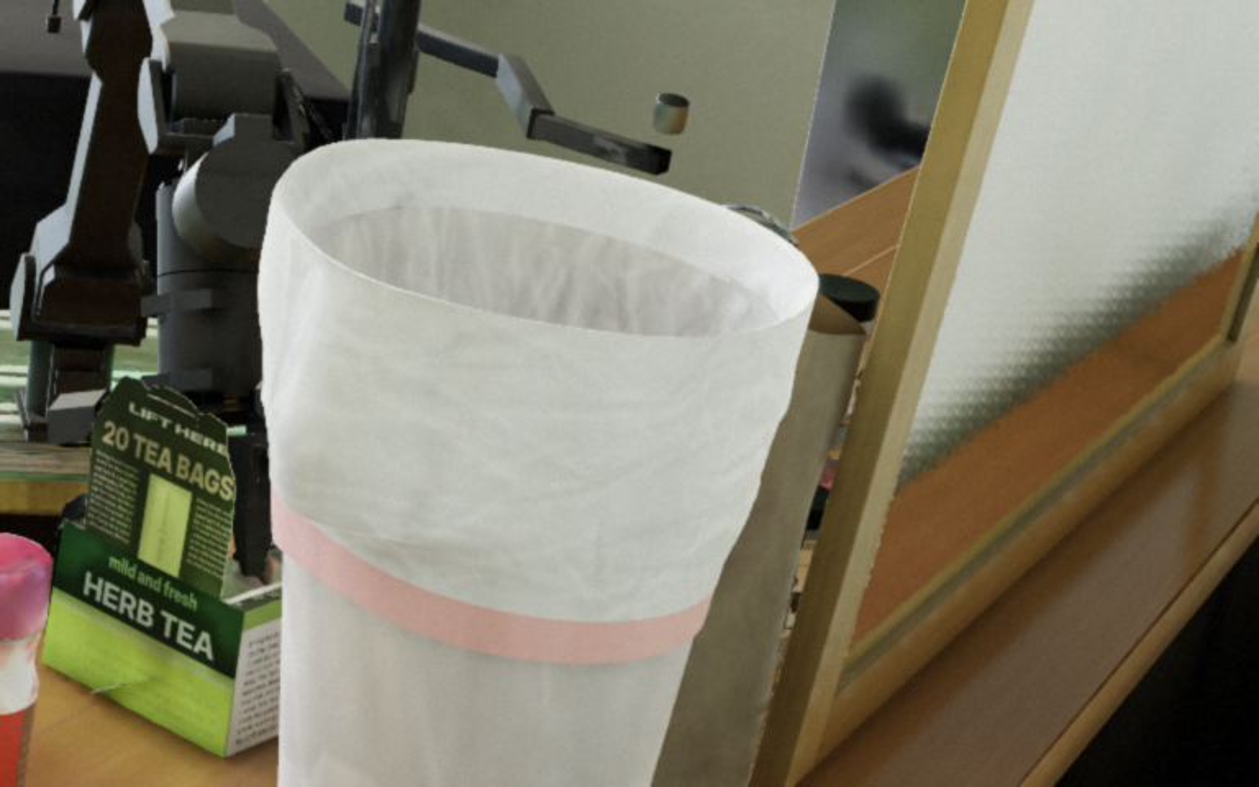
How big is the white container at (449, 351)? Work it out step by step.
Actual size ≈ 21.9 cm
Opposite edges: (262, 340), (763, 466)
Size in the image = √((763 − 262)² + (466 − 340)²) = 517 px
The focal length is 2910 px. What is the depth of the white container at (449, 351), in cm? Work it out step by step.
Distance from the camera = focal length × actual size / size in the image = 2910 × 21.9 / 517 = 123.3 cm
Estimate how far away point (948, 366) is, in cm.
153.7
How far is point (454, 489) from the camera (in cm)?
117.6
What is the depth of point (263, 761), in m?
1.467
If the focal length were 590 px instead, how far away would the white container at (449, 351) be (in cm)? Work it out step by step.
Distance from the camera = focal length × actual size / size in the image = 590 × 21.9 / 517 = 25.0 cm
